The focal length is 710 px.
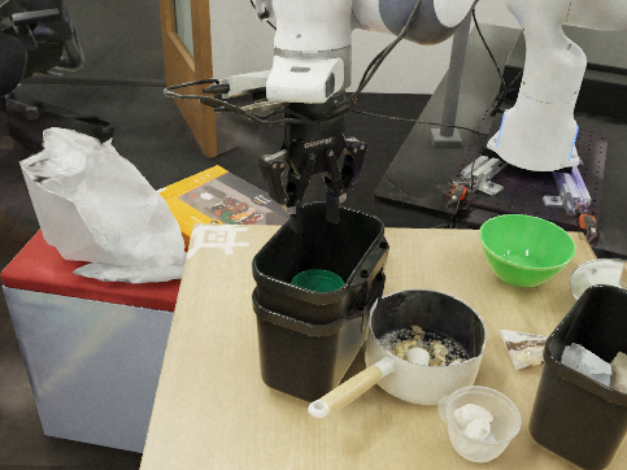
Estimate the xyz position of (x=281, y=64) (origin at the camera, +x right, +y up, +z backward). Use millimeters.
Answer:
(-35, 184, -765)

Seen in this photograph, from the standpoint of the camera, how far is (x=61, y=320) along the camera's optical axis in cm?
153.6

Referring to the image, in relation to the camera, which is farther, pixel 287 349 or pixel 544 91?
pixel 544 91

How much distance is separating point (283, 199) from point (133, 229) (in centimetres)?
63.0

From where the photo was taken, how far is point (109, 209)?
1.351 meters

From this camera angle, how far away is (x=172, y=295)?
4.720 feet

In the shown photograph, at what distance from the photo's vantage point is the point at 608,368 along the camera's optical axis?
89.7 centimetres

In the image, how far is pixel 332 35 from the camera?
75.8 centimetres

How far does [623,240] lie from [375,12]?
0.852 meters

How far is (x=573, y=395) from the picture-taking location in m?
0.832

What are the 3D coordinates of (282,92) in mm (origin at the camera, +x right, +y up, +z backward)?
(-32, 148, -737)

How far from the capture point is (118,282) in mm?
1469

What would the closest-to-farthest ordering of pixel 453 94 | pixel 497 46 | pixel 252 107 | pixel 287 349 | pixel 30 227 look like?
pixel 252 107
pixel 287 349
pixel 453 94
pixel 497 46
pixel 30 227

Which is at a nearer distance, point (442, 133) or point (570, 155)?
point (570, 155)

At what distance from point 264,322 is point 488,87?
4.241 feet

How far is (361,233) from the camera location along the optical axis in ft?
3.237

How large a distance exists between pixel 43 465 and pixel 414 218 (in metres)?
1.575
